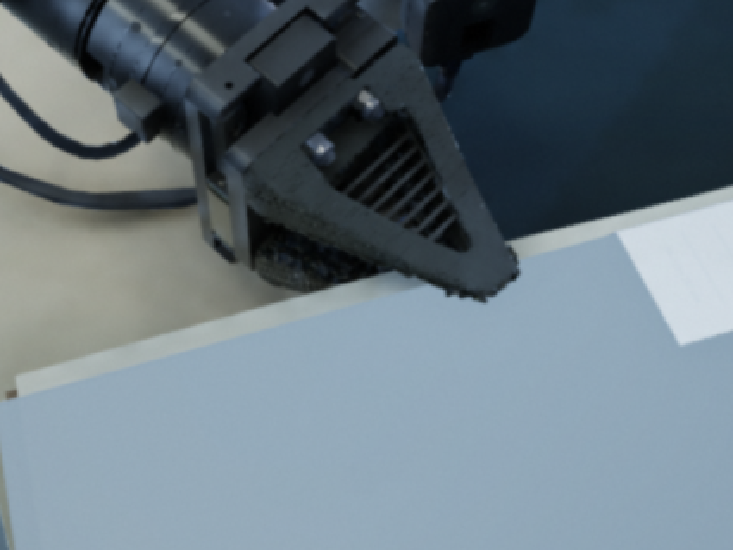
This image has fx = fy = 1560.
[request] Tell me how far into the scene point (349, 233) sits, measured from the camera.
[reply] Approximately 45.9cm.
[request] Say whether point (2, 106) is located less than 130cm from the camera that shot this. Return a boolean.
[reply] True
[request] So how far away from us is point (471, 278) in this picture?
[reply] Approximately 46.2cm.
[request] Check if point (509, 83) is closer to camera than point (416, 90). Return a boolean.
[reply] False
[request] I'd like the distance from the camera to point (111, 343).
[reply] Approximately 55.2cm.
[request] Not the pixel distance, the real one: how far is point (2, 106) from point (349, 233)?
[reply] Approximately 23.9cm.
[request] I want to know how far point (111, 343) is from point (416, 90).
[reply] Approximately 15.4cm.
[request] Is point (544, 126) more than 26cm from where the picture was taken? Return a boolean.
[reply] True
